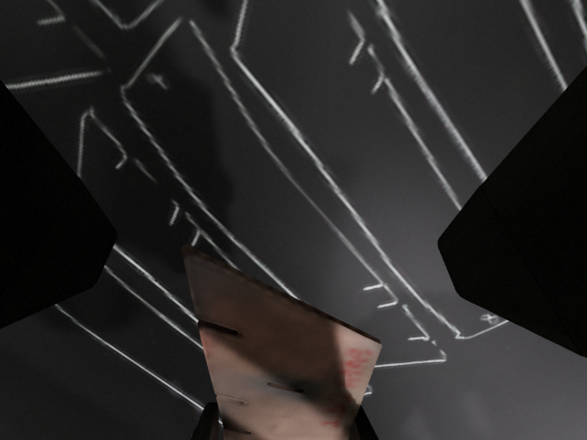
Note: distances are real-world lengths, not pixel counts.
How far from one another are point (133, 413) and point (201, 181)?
18.5 cm

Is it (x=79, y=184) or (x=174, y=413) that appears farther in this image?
(x=174, y=413)

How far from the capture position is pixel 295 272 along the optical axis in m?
0.158

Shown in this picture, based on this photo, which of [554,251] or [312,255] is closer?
[554,251]

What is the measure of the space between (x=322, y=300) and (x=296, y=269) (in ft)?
0.087

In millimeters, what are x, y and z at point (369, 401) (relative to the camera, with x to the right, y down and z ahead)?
(53, 129, 196)

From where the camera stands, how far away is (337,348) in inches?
2.54

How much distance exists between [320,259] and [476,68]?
110 mm

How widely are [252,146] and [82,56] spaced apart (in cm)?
8.0

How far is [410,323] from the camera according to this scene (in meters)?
0.174

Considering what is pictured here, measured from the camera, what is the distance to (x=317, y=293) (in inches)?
6.43

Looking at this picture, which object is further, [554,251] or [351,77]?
[351,77]

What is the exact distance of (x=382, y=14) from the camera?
119mm

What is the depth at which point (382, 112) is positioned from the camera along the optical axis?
0.132m

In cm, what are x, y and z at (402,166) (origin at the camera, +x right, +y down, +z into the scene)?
(5.2, -2.5, 14.1)

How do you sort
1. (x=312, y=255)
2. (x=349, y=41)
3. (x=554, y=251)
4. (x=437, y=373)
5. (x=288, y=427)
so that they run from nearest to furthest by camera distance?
(x=554, y=251)
(x=288, y=427)
(x=349, y=41)
(x=312, y=255)
(x=437, y=373)

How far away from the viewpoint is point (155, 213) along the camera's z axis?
142mm

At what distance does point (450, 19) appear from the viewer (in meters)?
0.121

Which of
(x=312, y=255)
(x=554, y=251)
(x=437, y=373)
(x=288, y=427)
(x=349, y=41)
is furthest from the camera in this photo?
(x=437, y=373)

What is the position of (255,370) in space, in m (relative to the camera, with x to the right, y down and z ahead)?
(-0.010, 0.039, 0.069)

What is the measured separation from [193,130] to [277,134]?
39mm

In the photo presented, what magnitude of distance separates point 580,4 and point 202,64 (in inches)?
5.99

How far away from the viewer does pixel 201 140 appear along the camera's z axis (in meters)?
0.131
